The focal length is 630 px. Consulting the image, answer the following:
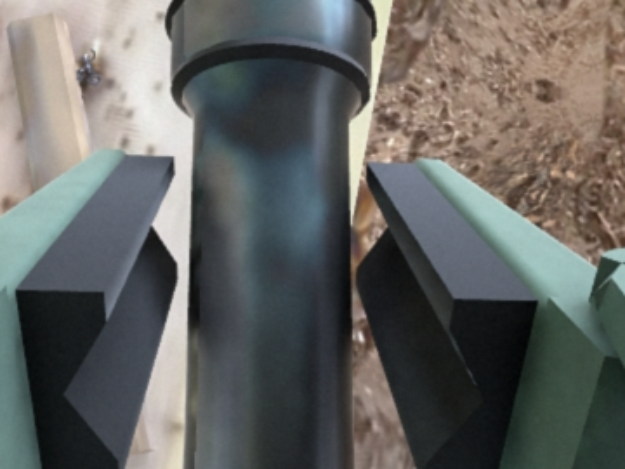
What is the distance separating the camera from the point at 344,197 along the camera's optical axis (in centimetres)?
9.4

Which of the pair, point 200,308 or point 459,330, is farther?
point 200,308

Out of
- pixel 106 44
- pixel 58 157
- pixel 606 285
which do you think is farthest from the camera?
pixel 106 44

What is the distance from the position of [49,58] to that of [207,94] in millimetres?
89

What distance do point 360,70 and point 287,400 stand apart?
0.050 meters

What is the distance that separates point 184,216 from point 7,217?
0.093 metres

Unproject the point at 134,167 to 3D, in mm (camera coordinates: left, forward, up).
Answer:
(26, 91, 10)

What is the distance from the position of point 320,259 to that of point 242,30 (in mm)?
35

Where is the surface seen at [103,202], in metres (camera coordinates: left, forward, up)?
(0.025, 0.075, 0.004)

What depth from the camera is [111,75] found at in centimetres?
17.0

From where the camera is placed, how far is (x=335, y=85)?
0.096 meters

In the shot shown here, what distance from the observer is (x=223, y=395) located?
0.079 m

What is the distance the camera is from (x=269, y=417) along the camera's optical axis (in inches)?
3.05

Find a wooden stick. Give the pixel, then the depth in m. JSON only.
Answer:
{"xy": [42, 91], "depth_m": 0.159}

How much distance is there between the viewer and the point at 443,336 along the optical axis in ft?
0.236

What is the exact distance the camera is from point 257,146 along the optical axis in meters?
0.089

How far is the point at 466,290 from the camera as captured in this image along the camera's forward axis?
2.25 inches
